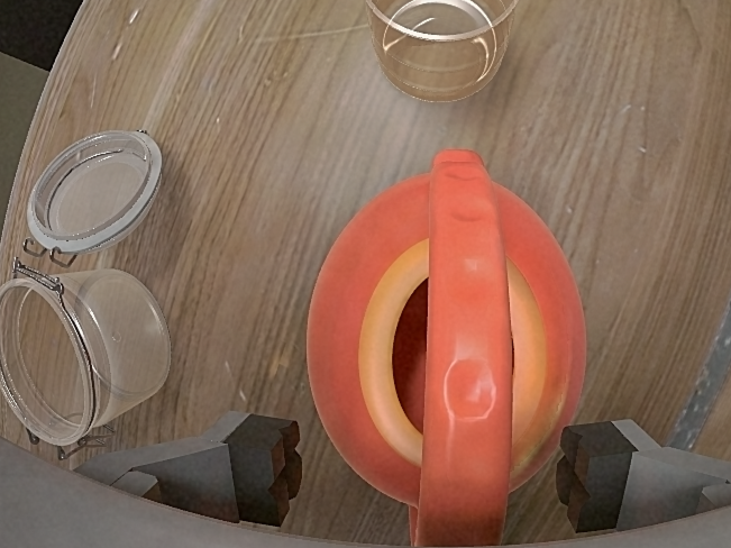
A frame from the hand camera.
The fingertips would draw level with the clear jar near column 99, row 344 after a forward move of 6.7 cm.
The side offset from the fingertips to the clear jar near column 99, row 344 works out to 14.5 cm to the left.
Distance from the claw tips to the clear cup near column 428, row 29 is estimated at 19.1 cm.
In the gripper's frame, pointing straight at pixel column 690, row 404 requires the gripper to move down.
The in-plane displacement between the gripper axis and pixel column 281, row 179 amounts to 7.4 cm to the left and 7.2 cm up.
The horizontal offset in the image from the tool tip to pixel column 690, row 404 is 14.9 cm to the right.
